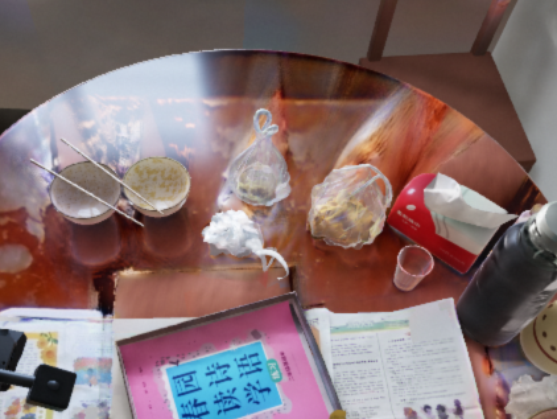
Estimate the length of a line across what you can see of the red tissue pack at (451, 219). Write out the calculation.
Real size: about 17.2 cm
Edge pixels: (404, 187), (487, 243)
Apparent size = sqrt((487 - 404)^2 + (243 - 187)^2) = 100 px
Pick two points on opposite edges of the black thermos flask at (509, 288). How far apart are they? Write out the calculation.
Real size: about 11.1 cm
Edge pixels: (480, 266), (539, 311)
Apparent size = sqrt((539 - 480)^2 + (311 - 266)^2) = 74 px
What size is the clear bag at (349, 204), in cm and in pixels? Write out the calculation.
Real size: about 14.4 cm
Edge pixels: (344, 247), (355, 165)
Apparent size = sqrt((355 - 344)^2 + (247 - 165)^2) = 83 px
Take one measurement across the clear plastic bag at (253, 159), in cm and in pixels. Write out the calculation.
Real size: about 9.3 cm
Edge pixels: (231, 165), (280, 153)
Apparent size = sqrt((280 - 231)^2 + (165 - 153)^2) = 50 px
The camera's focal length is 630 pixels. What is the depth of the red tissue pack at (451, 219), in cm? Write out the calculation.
Depth = focal length * real size / apparent size = 630 * 17.2 / 100 = 108.4 cm
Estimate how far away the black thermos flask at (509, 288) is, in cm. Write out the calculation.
Depth = focal length * real size / apparent size = 630 * 11.1 / 74 = 94.5 cm
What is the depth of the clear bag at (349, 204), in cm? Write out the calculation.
Depth = focal length * real size / apparent size = 630 * 14.4 / 83 = 109.3 cm
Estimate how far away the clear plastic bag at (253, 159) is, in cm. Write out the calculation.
Depth = focal length * real size / apparent size = 630 * 9.3 / 50 = 117.2 cm
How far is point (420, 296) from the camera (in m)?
1.11
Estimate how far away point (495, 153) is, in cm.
128.3
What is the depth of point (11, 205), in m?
1.13
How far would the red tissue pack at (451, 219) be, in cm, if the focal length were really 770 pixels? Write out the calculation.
Depth = focal length * real size / apparent size = 770 * 17.2 / 100 = 132.4 cm
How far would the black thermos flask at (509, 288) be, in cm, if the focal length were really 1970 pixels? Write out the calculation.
Depth = focal length * real size / apparent size = 1970 * 11.1 / 74 = 295.5 cm
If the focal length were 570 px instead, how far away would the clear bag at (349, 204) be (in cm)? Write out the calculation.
Depth = focal length * real size / apparent size = 570 * 14.4 / 83 = 98.9 cm
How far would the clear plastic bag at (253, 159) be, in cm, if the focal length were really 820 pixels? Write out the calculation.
Depth = focal length * real size / apparent size = 820 * 9.3 / 50 = 152.5 cm
